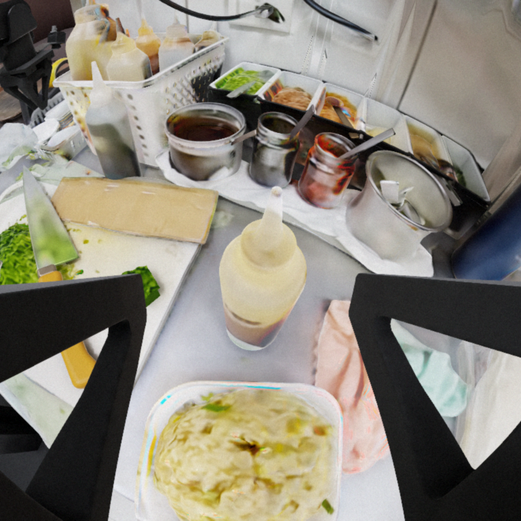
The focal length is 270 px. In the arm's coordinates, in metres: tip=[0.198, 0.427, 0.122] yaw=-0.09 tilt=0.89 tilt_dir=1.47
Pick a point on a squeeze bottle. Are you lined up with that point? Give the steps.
Squeeze bottle: pixel (247, 272)
Going straight down, the gripper lands at: (229, 372)
Error right in the image ≈ 0.005 m
Error up in the image ≈ 0.035 m
Image right, in the arm's axes = (cos(yaw), sin(yaw)) = (cos(-0.09), sin(-0.09)) = (0.996, -0.090)
Image up, in the arm's axes = (-sin(yaw), cos(yaw)) = (0.090, 0.996)
Move = error right · image right + error up · image up = 0.005 · (0.996, -0.090) + 0.035 · (0.090, 0.996) = (0.008, 0.034) m
Goal = tip + move = (0.198, 0.427) + (0.008, 0.034) = (0.206, 0.461) m
Distance to move = √(0.008² + 0.034²) = 0.035 m
Lined up (within 0.02 m)? 0.035 ≥ 0.02, so no
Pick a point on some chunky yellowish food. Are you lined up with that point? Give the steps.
Chunky yellowish food: pixel (239, 470)
Going straight down, the gripper lands at: (229, 372)
Error right in the image ≈ 0.004 m
Error up in the image ≈ -0.078 m
Image right, in the arm's axes = (cos(yaw), sin(yaw)) = (cos(-0.09), sin(-0.09)) = (0.996, -0.090)
Image up, in the arm's axes = (-sin(yaw), cos(yaw)) = (0.090, 0.996)
Move = error right · image right + error up · image up = 0.004 · (0.996, -0.090) + (-0.078) · (0.090, 0.996) = (-0.003, -0.078) m
Goal = tip + move = (0.198, 0.427) + (-0.003, -0.078) = (0.195, 0.349) m
Distance to move = √((-0.003)² + (-0.078)²) = 0.078 m
Lined up (within 0.02 m)? 0.078 ≥ 0.02, so no
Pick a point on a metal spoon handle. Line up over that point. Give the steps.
Metal spoon handle: pixel (378, 137)
Going straight down, the gripper lands at: (229, 372)
Error right in the image ≈ 0.172 m
Error up in the image ≈ 0.218 m
Image right, in the arm's axes = (cos(yaw), sin(yaw)) = (cos(-0.09), sin(-0.09)) = (0.996, -0.090)
Image up, in the arm's axes = (-sin(yaw), cos(yaw)) = (0.090, 0.996)
Move = error right · image right + error up · image up = 0.172 · (0.996, -0.090) + 0.218 · (0.090, 0.996) = (0.191, 0.202) m
Goal = tip + move = (0.198, 0.427) + (0.191, 0.202) = (0.389, 0.629) m
Distance to move = √(0.191² + 0.202²) = 0.278 m
Lined up to begin with (within 0.02 m)? 0.278 ≥ 0.02, so no
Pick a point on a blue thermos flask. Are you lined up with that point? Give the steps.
Blue thermos flask: pixel (494, 253)
Going straight down, the gripper lands at: (229, 372)
Error right in the image ≈ 0.326 m
Error up in the image ≈ 0.085 m
Image right, in the arm's axes = (cos(yaw), sin(yaw)) = (cos(-0.09), sin(-0.09)) = (0.996, -0.090)
Image up, in the arm's axes = (-sin(yaw), cos(yaw)) = (0.090, 0.996)
Move = error right · image right + error up · image up = 0.326 · (0.996, -0.090) + 0.085 · (0.090, 0.996) = (0.332, 0.055) m
Goal = tip + move = (0.198, 0.427) + (0.332, 0.055) = (0.530, 0.482) m
Distance to move = √(0.332² + 0.055²) = 0.337 m
Lined up (within 0.02 m)? 0.337 ≥ 0.02, so no
